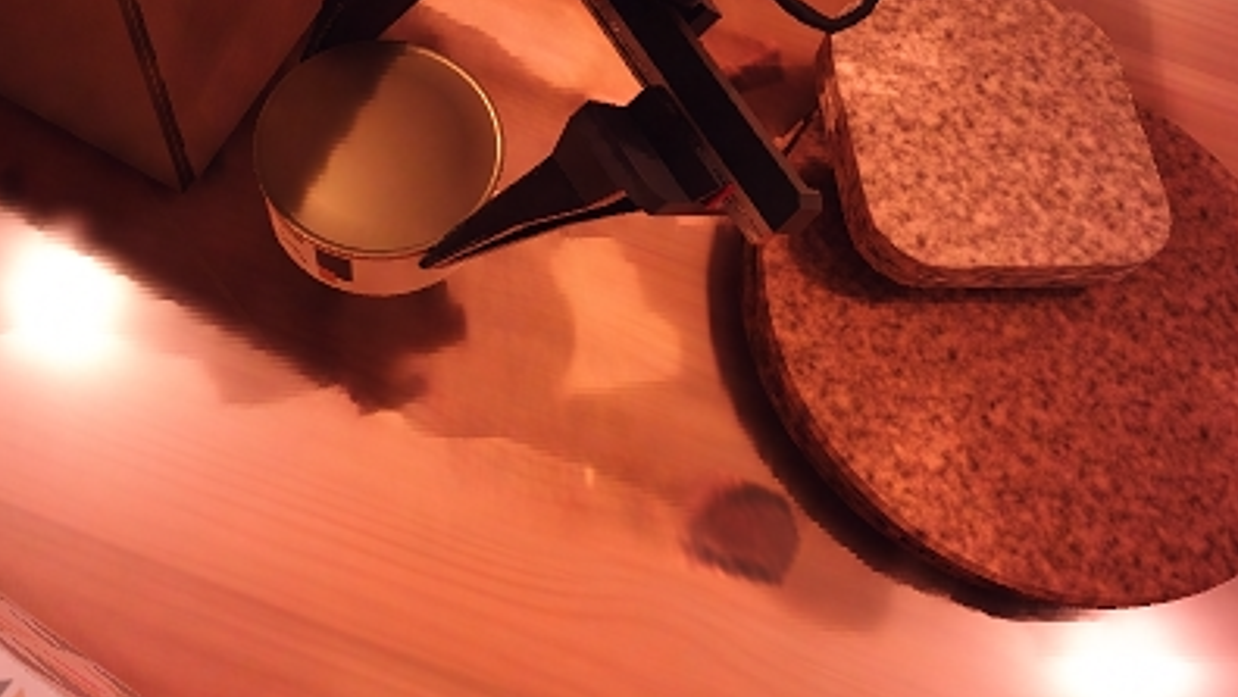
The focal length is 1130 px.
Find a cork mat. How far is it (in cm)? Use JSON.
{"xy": [870, 517], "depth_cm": 33.6}
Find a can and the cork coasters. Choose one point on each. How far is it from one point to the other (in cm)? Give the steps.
Can: at (386, 132), depth ~ 30.9 cm
Cork coasters: at (951, 170), depth ~ 35.0 cm
Difference in the image plane ~ 17.1 cm
Depth difference = 35.0 - 30.9 = 4.1 cm
Total distance = sqrt(difference in the image plane**2 + depth difference**2) = sqrt(17.1**2 + 4.1**2) = 17.6 cm
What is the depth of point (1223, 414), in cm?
35.0
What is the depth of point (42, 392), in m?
0.333
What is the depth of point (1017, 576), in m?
0.320
